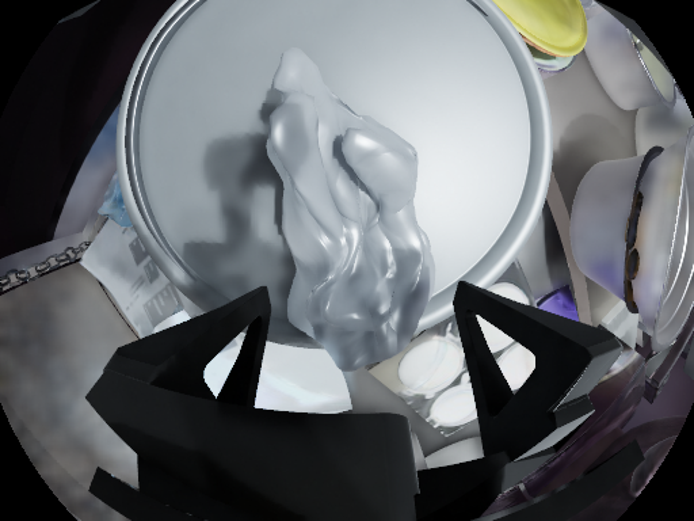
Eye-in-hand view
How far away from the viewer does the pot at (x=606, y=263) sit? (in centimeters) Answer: about 26.5 cm
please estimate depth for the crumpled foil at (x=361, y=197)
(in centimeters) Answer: about 13.0 cm
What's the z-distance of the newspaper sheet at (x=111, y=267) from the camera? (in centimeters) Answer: about 35.9 cm
